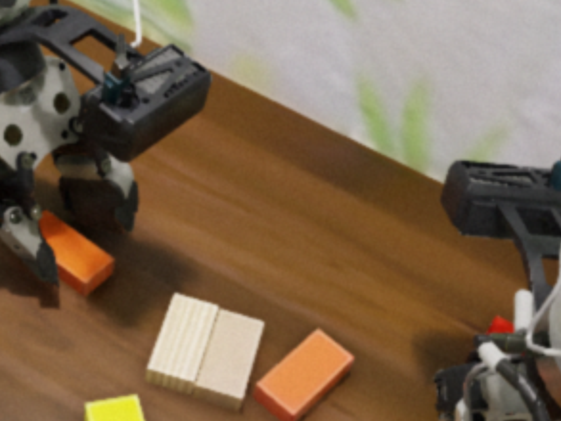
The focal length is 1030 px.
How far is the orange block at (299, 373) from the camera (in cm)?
62.2
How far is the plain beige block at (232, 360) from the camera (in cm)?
63.1
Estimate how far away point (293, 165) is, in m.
0.757
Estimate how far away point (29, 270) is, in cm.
65.2
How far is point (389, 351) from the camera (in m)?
0.658
